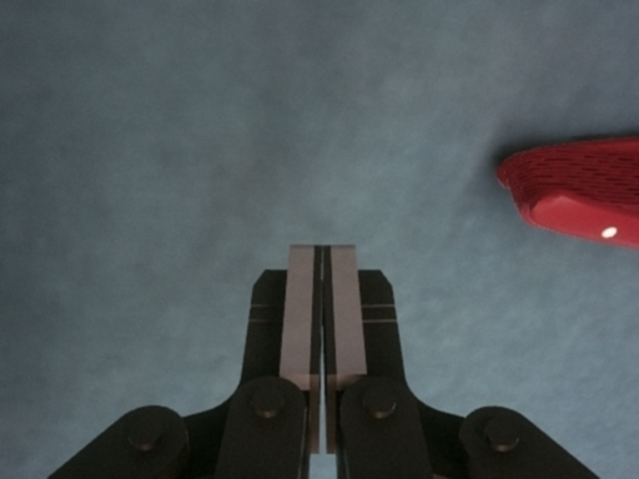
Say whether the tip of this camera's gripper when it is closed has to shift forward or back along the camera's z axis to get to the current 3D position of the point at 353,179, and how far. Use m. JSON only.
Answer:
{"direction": "forward", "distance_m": 0.038}

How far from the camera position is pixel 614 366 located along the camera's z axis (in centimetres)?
25.9

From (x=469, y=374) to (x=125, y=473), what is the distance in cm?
16.2

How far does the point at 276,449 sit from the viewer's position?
10.7 centimetres

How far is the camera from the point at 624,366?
0.853 ft

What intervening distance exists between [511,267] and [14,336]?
5.65 inches

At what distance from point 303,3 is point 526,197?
71mm

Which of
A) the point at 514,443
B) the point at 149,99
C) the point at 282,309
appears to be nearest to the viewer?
the point at 514,443

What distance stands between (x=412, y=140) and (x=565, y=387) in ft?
0.42

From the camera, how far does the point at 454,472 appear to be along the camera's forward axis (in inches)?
4.32

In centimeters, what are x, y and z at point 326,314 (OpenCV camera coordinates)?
(0.1, 1.4, 13.1)

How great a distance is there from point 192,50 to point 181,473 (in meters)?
0.09

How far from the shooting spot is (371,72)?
17.1 centimetres

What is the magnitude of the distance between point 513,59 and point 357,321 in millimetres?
86

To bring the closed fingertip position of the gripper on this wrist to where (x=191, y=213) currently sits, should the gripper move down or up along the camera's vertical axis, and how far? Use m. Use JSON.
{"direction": "up", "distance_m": 0.019}

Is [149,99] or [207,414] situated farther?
[149,99]

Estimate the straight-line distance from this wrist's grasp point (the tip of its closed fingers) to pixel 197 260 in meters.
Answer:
0.06

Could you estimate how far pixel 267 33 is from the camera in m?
0.16

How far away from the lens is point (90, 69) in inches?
6.17

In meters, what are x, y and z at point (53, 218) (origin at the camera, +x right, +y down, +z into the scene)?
(-0.065, -0.005, 0.176)

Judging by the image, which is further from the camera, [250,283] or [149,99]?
[250,283]

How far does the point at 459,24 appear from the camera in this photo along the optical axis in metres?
0.17

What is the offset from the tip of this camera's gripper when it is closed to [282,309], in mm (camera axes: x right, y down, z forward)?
(-8, 1, -13)

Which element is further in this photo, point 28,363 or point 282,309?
point 28,363

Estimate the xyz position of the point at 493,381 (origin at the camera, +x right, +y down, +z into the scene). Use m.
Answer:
(0.060, 0.049, 0.249)

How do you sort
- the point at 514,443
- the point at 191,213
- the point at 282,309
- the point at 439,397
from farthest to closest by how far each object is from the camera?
the point at 439,397 > the point at 191,213 > the point at 282,309 > the point at 514,443

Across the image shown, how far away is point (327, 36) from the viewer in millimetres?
164
